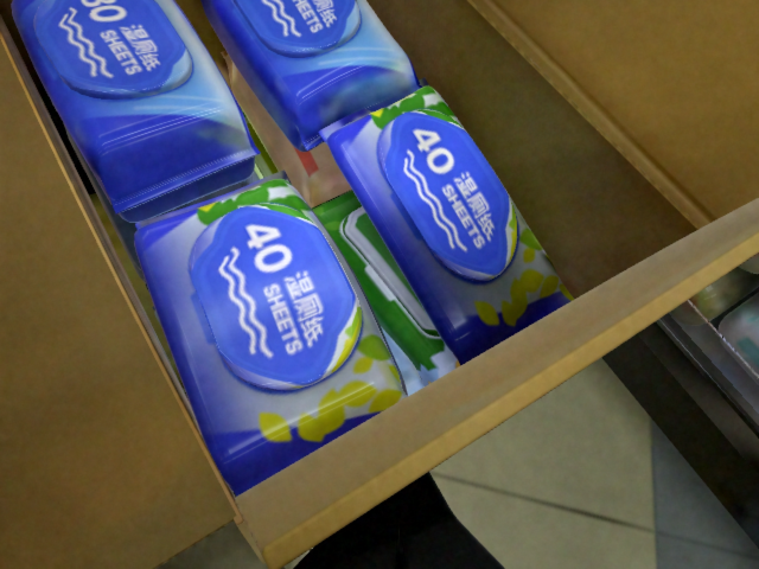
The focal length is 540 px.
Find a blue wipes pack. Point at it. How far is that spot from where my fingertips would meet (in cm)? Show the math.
Where the fingertips would meet: at (399, 461), depth ~ 11.2 cm
Blue wipes pack: at (176, 95), depth ~ 31.4 cm
Ahead = object depth - fingertip depth = 31.4 - 11.2 = 20.2 cm
Right of the fingertips ~ -12.1 cm
Down from the fingertips ~ -14.5 cm
Distance = sqrt(ahead**2 + right**2 + down**2) = sqrt(20.2**2 + (-12.1)**2 + (-14.5)**2) = 27.7 cm
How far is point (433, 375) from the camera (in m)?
0.34
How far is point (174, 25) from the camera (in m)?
0.34
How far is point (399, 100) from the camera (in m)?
0.39
